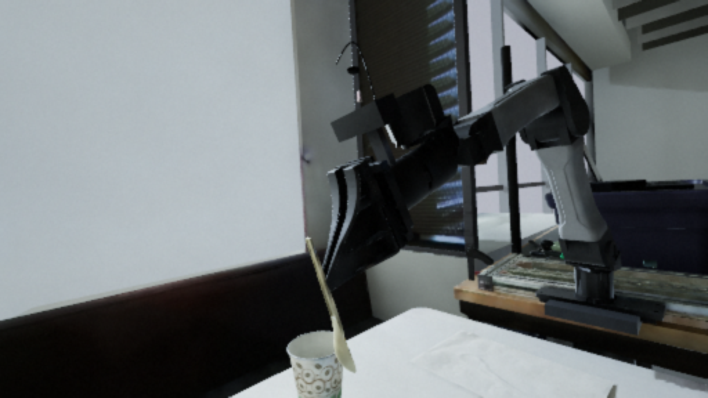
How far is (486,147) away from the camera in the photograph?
1.222ft

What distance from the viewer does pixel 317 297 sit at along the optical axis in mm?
1281

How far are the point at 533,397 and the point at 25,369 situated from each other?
3.563 ft

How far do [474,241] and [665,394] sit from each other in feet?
2.12

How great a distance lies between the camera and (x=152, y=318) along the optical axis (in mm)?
903

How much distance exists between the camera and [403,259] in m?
1.31

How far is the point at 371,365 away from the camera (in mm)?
607

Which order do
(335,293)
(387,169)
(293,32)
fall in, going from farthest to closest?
1. (293,32)
2. (335,293)
3. (387,169)

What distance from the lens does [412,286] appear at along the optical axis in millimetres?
1281

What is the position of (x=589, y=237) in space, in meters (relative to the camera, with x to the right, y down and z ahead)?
(0.433, 0.070, 0.567)

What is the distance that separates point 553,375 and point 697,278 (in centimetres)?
43.9

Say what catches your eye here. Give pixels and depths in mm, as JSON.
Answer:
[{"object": "cream spoon", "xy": [342, 354], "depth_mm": 307}, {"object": "dark navy panel", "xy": [646, 195], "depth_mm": 778}]

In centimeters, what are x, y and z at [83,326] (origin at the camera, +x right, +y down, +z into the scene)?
(-70.5, 33.3, 80.3)

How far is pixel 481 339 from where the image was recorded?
67.7cm

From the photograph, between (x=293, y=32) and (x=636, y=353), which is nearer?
(x=636, y=353)

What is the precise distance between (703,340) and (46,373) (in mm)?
1365

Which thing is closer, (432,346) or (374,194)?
(374,194)

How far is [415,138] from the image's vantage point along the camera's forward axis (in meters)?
0.34
